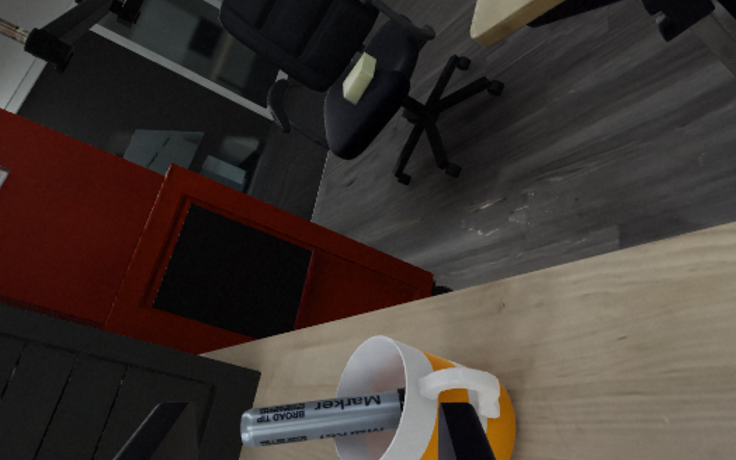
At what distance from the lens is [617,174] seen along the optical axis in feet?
4.498

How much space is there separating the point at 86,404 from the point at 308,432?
1.287 feet

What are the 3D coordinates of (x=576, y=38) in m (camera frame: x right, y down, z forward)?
(0.721, -0.663, 1.720)

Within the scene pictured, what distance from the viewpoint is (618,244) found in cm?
128.9

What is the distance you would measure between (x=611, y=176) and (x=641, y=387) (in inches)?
50.71

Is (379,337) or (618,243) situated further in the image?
(618,243)

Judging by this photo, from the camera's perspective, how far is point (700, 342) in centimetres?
22.5

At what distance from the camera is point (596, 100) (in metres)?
1.537

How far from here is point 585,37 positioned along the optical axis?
1686mm

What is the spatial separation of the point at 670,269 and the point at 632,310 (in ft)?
0.089

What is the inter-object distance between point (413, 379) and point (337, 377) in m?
0.242

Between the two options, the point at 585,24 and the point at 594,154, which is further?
the point at 585,24

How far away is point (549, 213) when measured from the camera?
1.530 meters

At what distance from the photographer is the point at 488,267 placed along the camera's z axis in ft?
5.511

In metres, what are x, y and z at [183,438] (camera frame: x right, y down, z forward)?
(-0.036, 0.040, 0.098)

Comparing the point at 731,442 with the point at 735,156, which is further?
the point at 735,156

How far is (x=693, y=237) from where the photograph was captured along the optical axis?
244 millimetres

